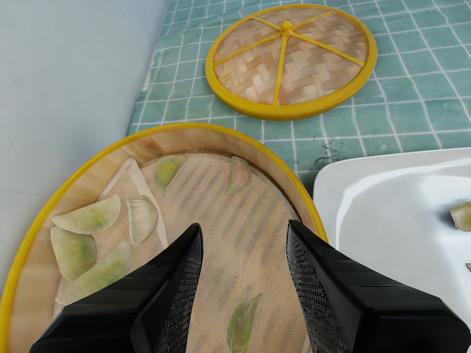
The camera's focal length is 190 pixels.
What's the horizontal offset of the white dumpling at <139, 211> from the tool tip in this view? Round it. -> 10 centimeters to the left
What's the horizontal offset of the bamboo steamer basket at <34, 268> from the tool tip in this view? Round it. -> 19 centimeters to the left
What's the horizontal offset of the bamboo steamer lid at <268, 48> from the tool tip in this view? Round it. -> 4 centimeters to the right
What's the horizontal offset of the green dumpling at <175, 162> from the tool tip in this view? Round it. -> 7 centimeters to the left
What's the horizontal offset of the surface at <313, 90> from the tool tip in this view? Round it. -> 10 centimeters to the right
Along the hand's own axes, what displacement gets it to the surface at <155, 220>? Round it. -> 9 centimeters to the left, 4 centimeters down, 8 centimeters forward
